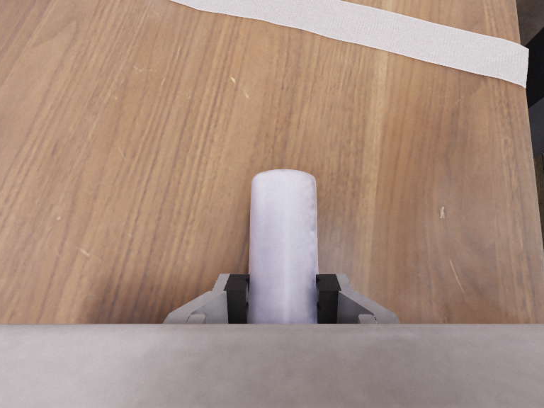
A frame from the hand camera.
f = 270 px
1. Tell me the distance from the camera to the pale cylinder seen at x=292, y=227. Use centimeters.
About 13 cm
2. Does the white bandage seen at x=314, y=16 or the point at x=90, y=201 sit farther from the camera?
The white bandage seen at x=314, y=16
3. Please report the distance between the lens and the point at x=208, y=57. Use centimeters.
About 22 cm
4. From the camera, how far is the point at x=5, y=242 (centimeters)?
About 18 cm
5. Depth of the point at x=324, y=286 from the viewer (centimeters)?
About 12 cm
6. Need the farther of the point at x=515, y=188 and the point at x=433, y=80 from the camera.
The point at x=433, y=80
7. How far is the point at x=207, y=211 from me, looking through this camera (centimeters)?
About 18 cm
